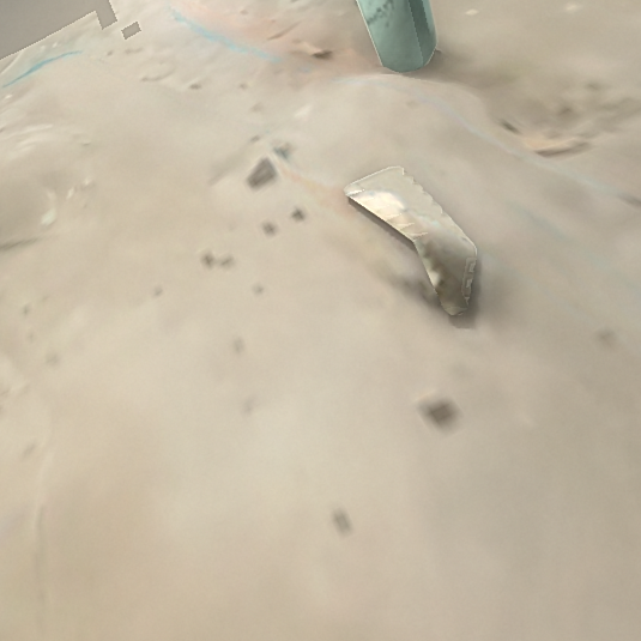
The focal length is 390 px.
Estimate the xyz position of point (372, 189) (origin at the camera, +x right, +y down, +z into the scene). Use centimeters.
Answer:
(2.5, -6.3, 19.0)

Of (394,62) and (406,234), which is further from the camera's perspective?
(394,62)

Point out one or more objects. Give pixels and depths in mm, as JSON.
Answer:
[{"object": "small beige bent strip", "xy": [436, 228], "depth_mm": 170}, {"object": "teal seat", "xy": [403, 35], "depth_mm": 247}]

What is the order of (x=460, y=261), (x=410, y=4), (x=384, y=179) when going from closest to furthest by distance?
1. (x=460, y=261)
2. (x=384, y=179)
3. (x=410, y=4)

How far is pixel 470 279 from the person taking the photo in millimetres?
158

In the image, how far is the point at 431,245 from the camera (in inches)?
6.60

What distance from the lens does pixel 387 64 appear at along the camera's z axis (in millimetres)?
268

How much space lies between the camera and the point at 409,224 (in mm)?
176

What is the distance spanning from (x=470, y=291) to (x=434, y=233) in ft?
0.10

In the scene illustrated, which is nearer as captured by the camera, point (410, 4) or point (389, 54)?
point (410, 4)

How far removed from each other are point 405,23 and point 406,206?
0.14m

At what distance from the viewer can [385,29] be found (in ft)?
0.82

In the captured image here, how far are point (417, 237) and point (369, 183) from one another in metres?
0.04

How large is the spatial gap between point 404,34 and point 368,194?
0.13 m

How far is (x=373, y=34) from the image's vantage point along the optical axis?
25.7 cm

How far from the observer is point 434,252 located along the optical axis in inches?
6.54

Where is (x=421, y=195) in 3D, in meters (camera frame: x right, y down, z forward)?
(0.046, -0.057, 0.181)

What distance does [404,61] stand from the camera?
0.852 feet
